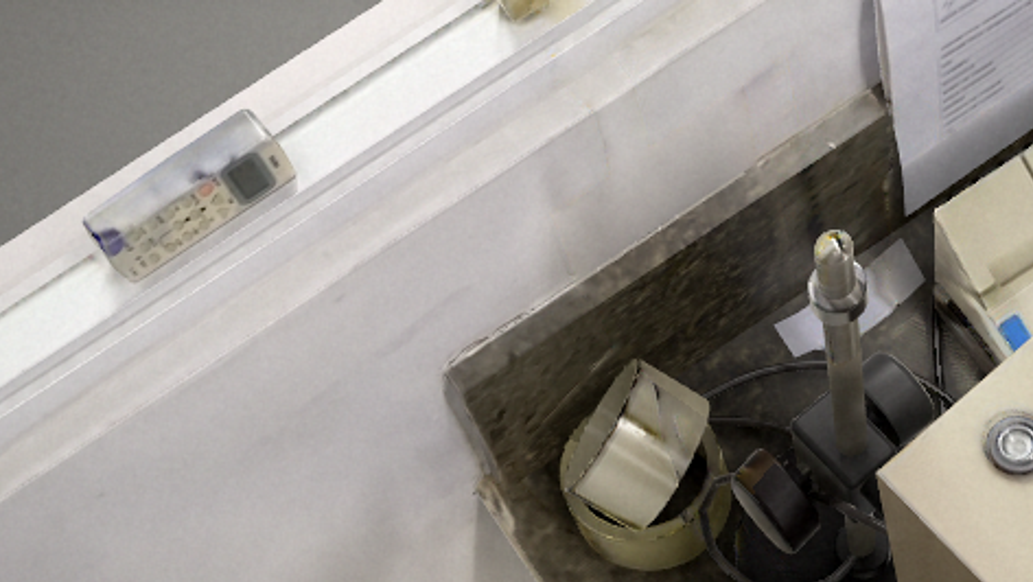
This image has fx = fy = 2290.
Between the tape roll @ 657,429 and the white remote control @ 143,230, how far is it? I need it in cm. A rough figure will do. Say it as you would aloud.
Thirty-three centimetres
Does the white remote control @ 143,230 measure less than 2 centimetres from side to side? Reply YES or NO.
NO
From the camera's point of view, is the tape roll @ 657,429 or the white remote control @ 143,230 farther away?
The tape roll
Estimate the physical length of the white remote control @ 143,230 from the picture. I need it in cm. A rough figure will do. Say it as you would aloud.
Nine centimetres
